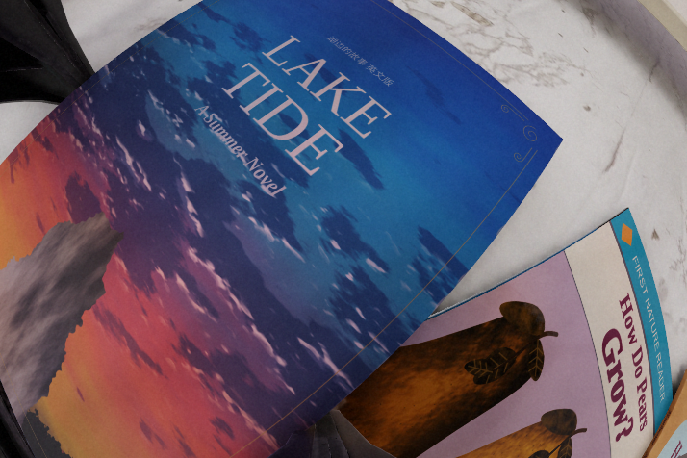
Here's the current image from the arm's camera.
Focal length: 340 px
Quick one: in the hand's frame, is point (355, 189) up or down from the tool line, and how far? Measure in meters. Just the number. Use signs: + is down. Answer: -0.060
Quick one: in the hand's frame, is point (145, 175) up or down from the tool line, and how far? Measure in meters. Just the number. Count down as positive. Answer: -0.064
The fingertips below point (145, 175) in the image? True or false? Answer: True
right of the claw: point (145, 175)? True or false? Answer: False
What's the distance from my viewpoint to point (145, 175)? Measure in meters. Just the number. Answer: 0.096
